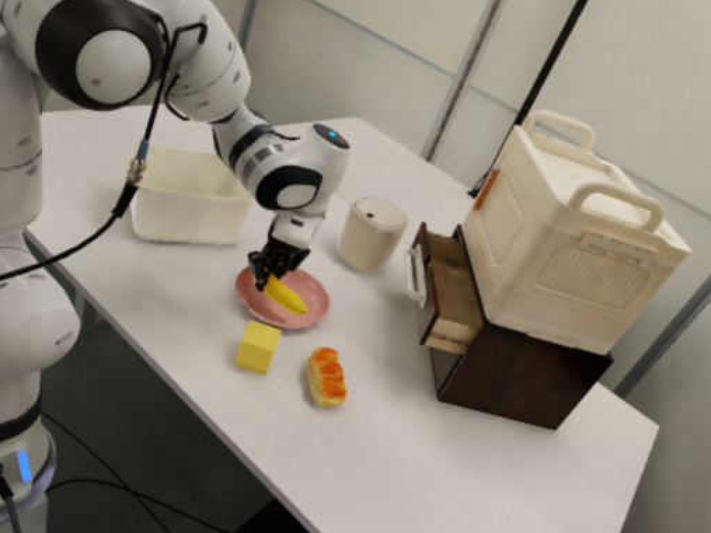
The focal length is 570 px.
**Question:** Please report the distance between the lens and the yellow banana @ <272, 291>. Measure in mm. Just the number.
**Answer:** 1094

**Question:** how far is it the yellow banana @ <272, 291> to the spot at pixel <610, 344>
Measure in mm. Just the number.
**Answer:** 630

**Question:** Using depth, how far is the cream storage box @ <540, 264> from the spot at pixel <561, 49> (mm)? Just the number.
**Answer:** 1082

